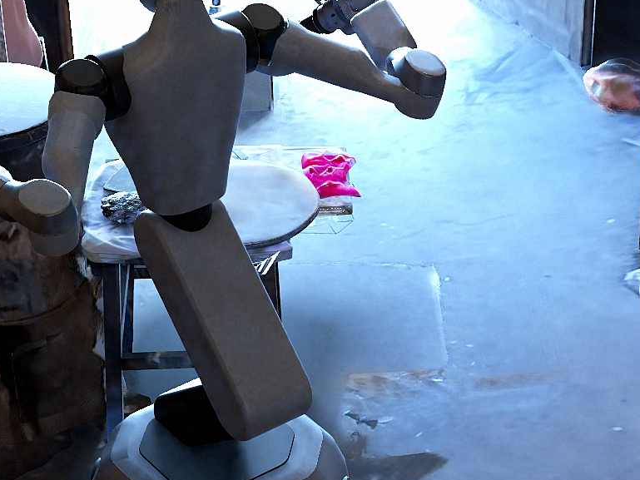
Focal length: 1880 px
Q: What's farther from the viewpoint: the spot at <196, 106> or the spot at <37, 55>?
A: The spot at <37, 55>
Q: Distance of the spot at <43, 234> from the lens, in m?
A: Approximately 3.32 m
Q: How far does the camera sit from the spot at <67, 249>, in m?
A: Approximately 3.37 m
